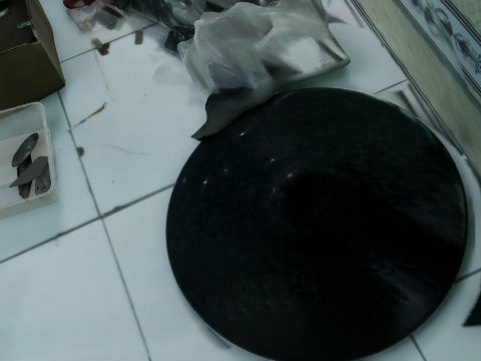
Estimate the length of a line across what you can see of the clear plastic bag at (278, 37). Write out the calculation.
True size ≈ 23.7 cm
Opposite edges: (193, 82), (325, 13)
Apparent size = √((325 - 193)² + (82 - 13)²) = 149 px
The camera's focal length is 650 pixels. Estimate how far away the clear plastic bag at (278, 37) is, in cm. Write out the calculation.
Depth = focal length · true size / apparent size = 650 · 23.7 / 149 = 103.4 cm
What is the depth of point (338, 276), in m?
0.840
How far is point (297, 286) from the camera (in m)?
0.841
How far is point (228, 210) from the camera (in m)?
0.908
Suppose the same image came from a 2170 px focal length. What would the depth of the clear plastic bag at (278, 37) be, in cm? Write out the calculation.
Depth = focal length · true size / apparent size = 2170 · 23.7 / 149 = 345.2 cm
